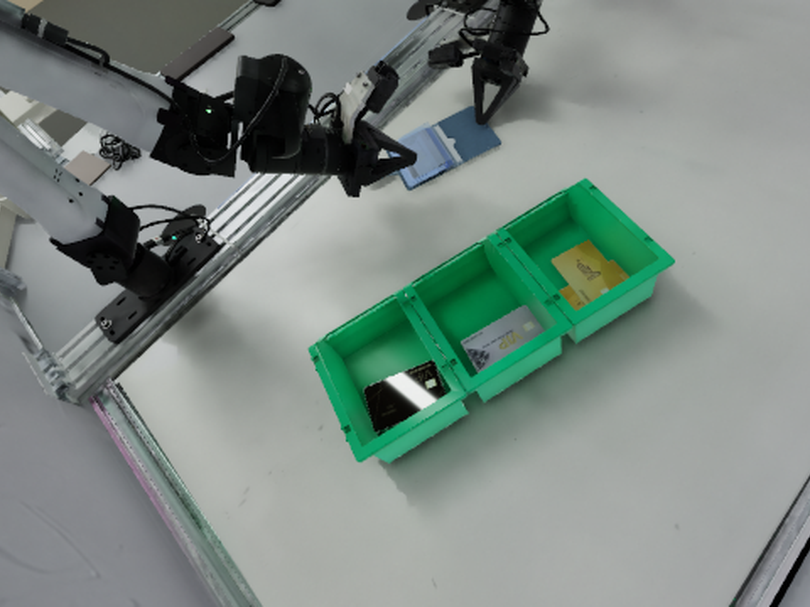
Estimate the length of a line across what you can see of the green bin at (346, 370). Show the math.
True size ~ 16.4 cm
Edges: (347, 322), (421, 443)
Apparent size = sqrt((421 - 347)**2 + (443 - 322)**2) = 142 px
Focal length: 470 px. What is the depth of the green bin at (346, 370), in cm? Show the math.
Distance = focal length * true size / apparent size = 470 * 16.4 / 142 = 54.3 cm
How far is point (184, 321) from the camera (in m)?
0.68
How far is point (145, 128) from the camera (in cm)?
45.2
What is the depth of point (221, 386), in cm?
60.7
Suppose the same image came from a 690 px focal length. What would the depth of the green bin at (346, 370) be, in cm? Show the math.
Distance = focal length * true size / apparent size = 690 * 16.4 / 142 = 79.7 cm
